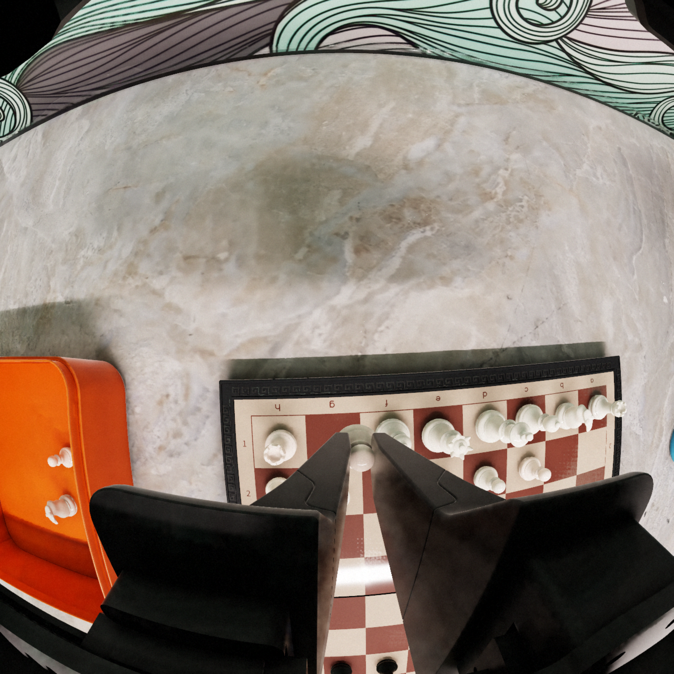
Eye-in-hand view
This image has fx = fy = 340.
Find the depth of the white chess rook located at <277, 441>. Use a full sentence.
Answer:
From the viewpoint of this photo, the white chess rook located at <277, 441> is 0.173 m away.
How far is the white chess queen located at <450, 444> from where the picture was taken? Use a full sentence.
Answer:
The distance from the camera to the white chess queen located at <450, 444> is 0.149 m.
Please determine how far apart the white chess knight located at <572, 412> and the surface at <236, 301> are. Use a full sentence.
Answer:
The white chess knight located at <572, 412> and the surface at <236, 301> are 0.228 m apart.
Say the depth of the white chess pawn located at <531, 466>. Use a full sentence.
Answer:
The distance from the camera to the white chess pawn located at <531, 466> is 0.177 m.
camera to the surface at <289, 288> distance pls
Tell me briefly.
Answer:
The surface at <289, 288> is at a depth of 0.213 m.
